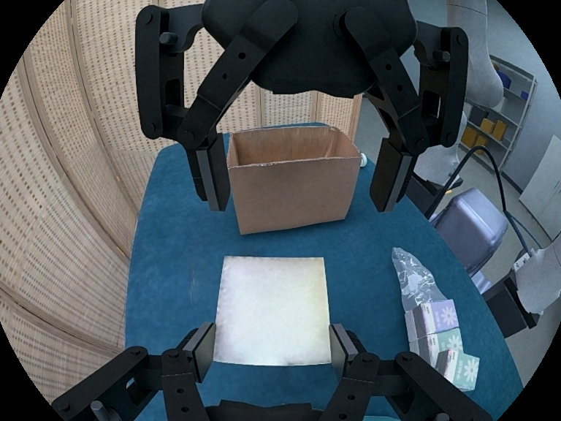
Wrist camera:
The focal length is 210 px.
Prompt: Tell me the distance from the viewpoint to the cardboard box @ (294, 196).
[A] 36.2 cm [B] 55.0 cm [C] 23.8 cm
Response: A

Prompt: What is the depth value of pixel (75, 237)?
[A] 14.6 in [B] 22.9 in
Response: B

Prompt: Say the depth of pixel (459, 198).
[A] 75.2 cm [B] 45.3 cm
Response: B

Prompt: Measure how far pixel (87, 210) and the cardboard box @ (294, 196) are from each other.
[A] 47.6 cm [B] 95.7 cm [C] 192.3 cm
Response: B

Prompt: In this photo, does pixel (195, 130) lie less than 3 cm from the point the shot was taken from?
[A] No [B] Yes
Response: A

